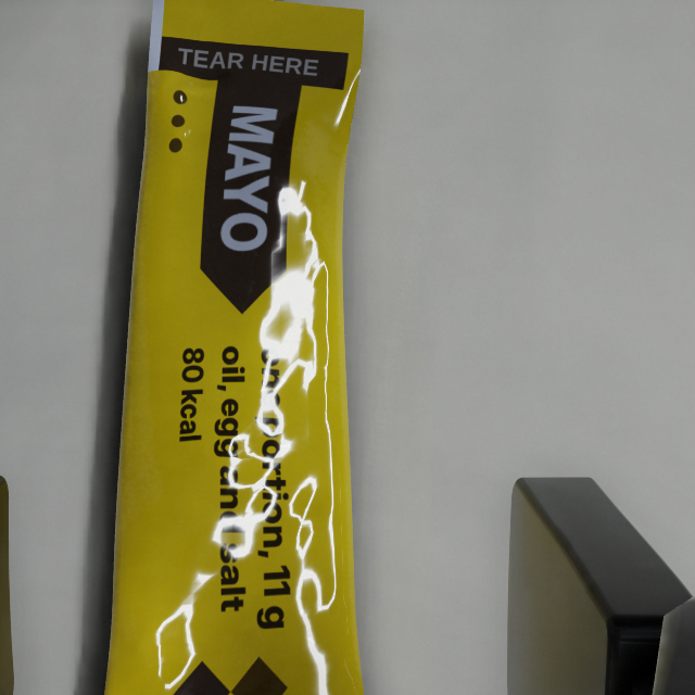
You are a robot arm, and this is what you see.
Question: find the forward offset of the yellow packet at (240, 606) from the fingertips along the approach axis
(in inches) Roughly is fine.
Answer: About 1 inch.

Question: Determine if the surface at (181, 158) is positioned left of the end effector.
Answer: yes

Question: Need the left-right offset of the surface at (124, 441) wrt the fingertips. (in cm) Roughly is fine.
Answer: Looks like 2 centimeters left.

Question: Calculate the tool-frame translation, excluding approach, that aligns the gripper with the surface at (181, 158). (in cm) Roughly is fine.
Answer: Shift 1 centimeter left and 4 centimeters up.

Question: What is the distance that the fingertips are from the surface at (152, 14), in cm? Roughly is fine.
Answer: Approximately 9 centimeters.

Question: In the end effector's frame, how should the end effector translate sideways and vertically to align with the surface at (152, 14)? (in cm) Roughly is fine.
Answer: You'd move 2 centimeters left and 6 centimeters up.

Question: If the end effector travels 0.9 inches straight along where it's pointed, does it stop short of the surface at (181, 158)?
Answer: yes

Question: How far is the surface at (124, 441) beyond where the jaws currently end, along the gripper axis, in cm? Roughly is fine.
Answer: About 4 centimeters.

